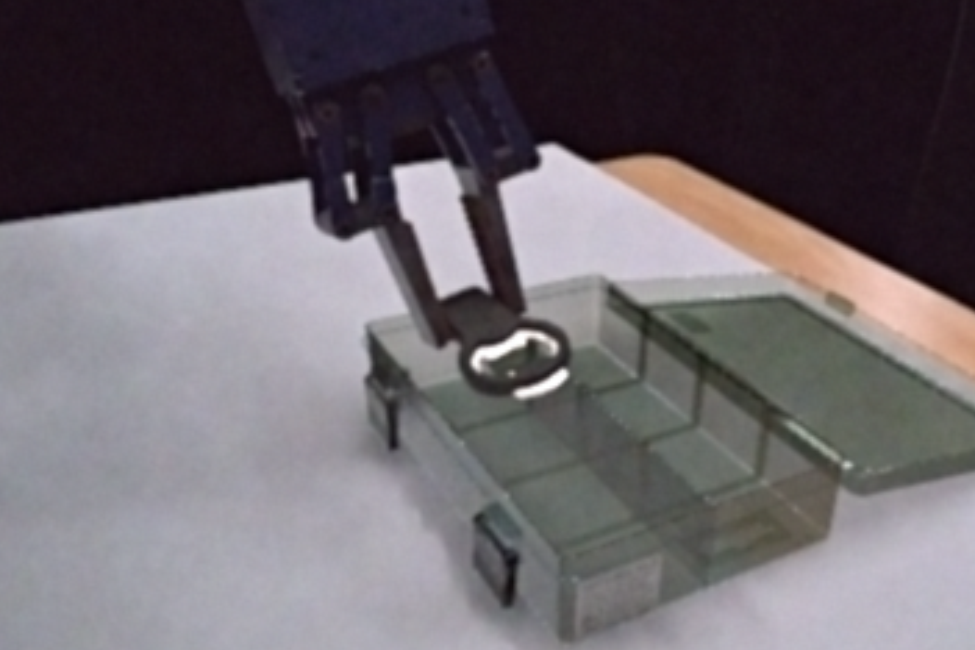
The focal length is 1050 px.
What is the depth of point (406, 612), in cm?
38.3
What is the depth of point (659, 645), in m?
0.374
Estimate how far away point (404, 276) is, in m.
0.426
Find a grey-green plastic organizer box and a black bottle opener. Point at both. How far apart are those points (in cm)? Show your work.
Grey-green plastic organizer box: at (759, 398), depth ≈ 45.0 cm
Black bottle opener: at (493, 320), depth ≈ 44.1 cm
Offset in the image plane ≈ 11.8 cm
Depth offset = 45.0 − 44.1 = 0.9 cm
Straight-line distance = √(offset in the image plane² + depth offset²) = √(11.8² + 0.9²) = 11.8 cm
